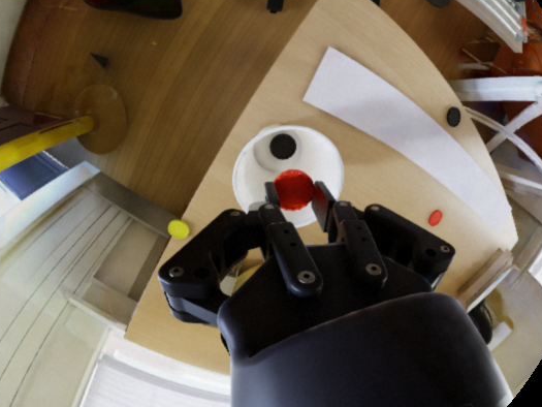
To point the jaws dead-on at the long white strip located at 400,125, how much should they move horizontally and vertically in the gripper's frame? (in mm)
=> 175 to the right, 41 up
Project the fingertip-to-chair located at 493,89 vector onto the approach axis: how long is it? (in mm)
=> 123
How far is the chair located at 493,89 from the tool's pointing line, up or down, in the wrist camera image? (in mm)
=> 139 up
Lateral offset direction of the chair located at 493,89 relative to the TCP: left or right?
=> right
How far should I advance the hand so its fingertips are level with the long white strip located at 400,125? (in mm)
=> 124
